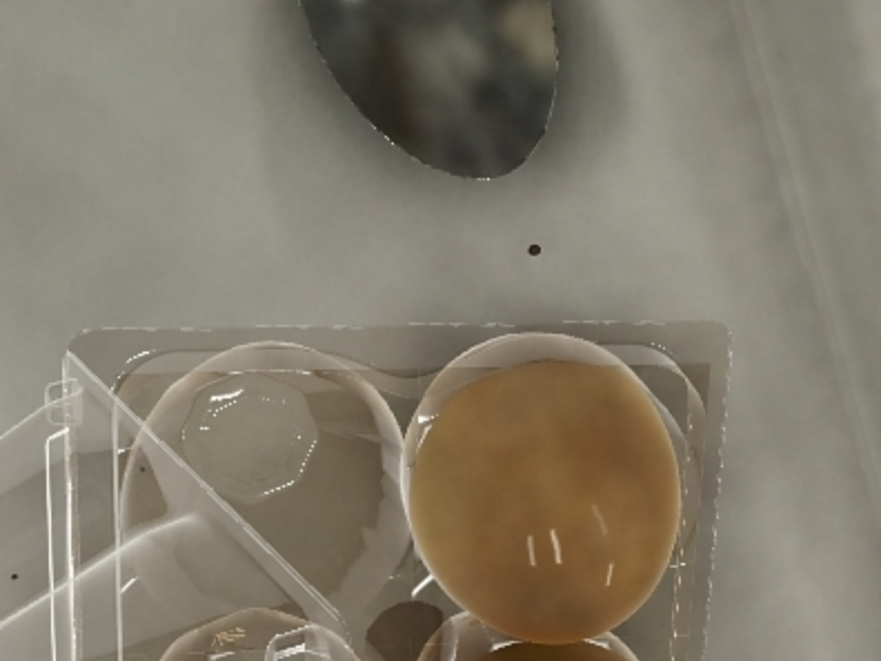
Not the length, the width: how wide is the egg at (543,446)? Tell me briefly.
Best guess: 4.2 cm.
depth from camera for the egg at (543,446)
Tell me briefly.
Somewhere near 23.6 cm.
